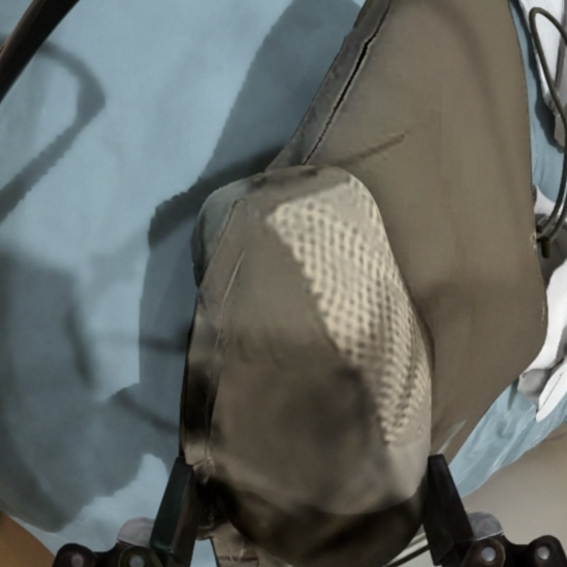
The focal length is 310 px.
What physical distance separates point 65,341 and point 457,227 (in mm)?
168

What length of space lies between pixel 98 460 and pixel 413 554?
128.3 centimetres

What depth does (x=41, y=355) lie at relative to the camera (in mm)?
112

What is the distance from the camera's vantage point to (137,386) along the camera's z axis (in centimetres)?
14.8

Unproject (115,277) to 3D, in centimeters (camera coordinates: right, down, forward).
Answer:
(-7.6, -0.3, 12.8)

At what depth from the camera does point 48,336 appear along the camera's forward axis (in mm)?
113

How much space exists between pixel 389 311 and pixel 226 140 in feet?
0.334

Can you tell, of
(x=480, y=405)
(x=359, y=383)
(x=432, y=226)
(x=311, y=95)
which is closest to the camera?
(x=359, y=383)

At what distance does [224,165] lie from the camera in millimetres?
134

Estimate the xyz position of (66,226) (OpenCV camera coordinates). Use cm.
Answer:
(-9.2, -2.4, 11.0)

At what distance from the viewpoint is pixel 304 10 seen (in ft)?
0.358

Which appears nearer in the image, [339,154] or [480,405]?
[339,154]

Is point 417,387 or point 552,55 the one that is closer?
point 417,387

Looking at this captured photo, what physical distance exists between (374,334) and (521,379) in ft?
1.317

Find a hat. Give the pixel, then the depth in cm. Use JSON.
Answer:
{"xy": [394, 154], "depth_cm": 8.5}

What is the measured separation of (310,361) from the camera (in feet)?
0.248

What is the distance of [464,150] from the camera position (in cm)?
8.6

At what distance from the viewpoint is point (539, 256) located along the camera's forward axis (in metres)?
0.218
